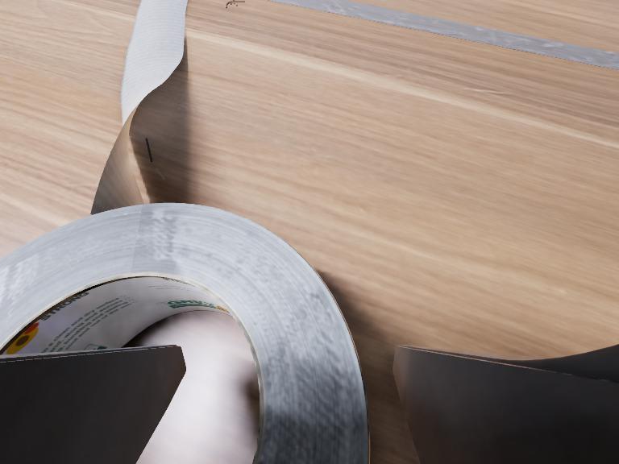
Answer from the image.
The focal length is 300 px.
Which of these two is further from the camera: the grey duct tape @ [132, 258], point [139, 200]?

point [139, 200]

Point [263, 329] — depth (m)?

0.09

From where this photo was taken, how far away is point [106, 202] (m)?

0.12

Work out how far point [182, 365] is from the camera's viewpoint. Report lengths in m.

0.10

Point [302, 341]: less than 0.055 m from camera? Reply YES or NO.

NO

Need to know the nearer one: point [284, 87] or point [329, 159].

point [329, 159]

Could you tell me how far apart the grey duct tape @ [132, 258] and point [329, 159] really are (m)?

0.12

